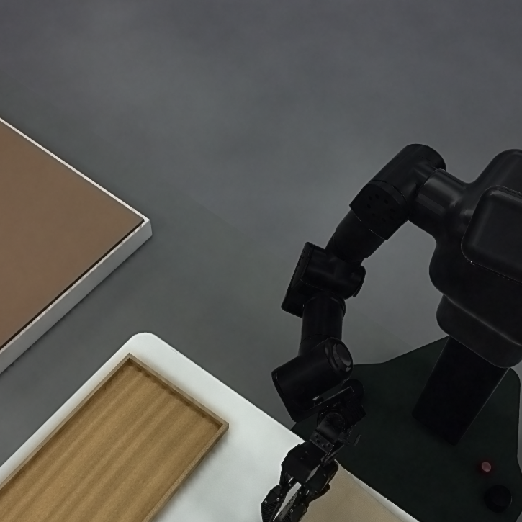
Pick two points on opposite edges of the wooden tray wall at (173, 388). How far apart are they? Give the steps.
Actual size ≈ 24.3 cm
Opposite edges: (130, 357), (223, 424)
Size in pixels = √((223 − 130)² + (424 − 357)²) = 115 px
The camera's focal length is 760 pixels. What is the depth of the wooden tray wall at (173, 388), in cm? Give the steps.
Depth = focal length × actual size ÷ size in pixels = 760 × 24.3 ÷ 115 = 160.6 cm
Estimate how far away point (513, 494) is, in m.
1.99
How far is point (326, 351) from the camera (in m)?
1.25
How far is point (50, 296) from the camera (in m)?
2.40
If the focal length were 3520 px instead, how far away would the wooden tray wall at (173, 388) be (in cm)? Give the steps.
Depth = focal length × actual size ÷ size in pixels = 3520 × 24.3 ÷ 115 = 743.8 cm
